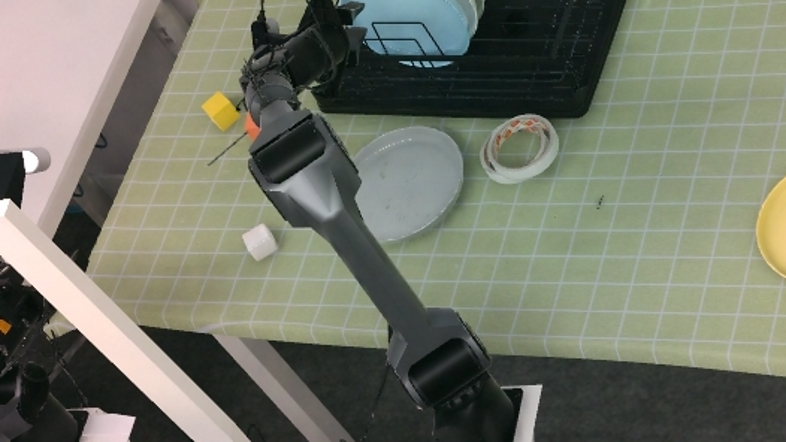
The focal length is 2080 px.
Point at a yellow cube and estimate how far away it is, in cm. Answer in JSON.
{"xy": [218, 103], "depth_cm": 293.1}
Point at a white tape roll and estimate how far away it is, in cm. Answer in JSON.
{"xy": [507, 172], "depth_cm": 264.7}
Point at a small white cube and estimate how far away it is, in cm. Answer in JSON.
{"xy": [260, 238], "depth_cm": 275.4}
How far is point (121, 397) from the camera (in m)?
3.708
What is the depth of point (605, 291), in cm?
252.1
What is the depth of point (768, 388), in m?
3.203
